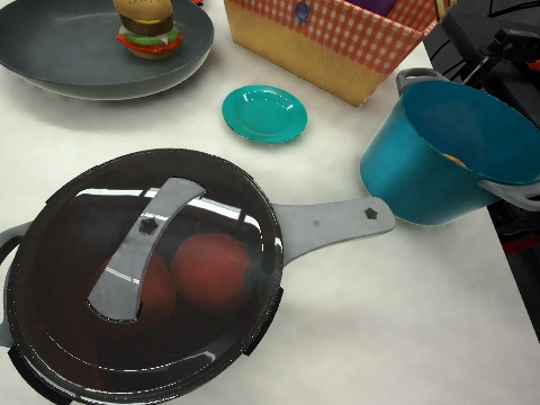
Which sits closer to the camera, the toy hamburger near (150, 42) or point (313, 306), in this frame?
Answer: point (313, 306)
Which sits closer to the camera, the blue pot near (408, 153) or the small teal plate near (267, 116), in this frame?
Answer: the blue pot
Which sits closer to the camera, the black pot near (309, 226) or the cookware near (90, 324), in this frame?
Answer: the cookware
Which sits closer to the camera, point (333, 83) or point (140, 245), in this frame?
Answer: point (140, 245)
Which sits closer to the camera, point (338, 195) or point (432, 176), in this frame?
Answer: point (432, 176)
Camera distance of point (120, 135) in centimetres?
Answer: 22.6 cm
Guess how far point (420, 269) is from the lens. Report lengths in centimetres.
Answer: 21.1 cm
